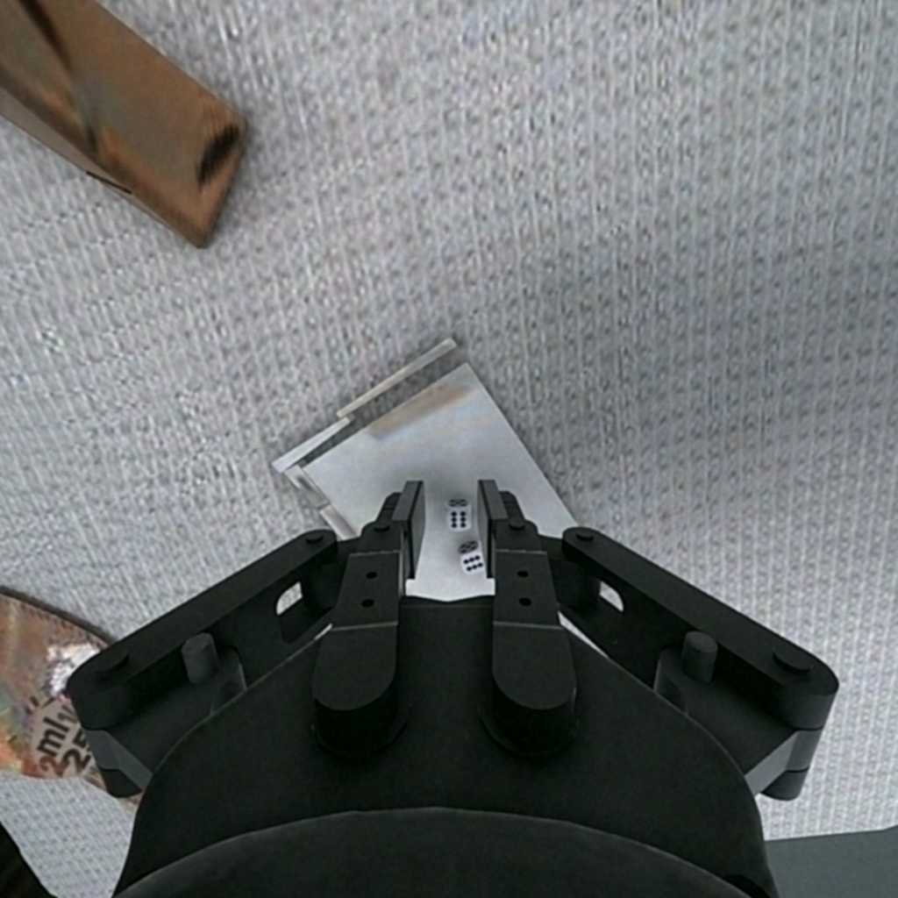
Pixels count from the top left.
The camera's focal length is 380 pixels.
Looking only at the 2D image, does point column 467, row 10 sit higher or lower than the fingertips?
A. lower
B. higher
B.
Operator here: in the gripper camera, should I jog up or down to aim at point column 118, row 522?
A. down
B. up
A.
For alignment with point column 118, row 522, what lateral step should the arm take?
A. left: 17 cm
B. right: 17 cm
A.
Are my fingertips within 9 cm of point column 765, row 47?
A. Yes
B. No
B.
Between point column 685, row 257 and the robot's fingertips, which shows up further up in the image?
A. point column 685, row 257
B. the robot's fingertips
A.
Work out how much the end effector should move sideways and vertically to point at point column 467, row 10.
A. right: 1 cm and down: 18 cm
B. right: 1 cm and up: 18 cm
B.
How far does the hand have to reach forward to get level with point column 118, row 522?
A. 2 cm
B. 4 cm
B.
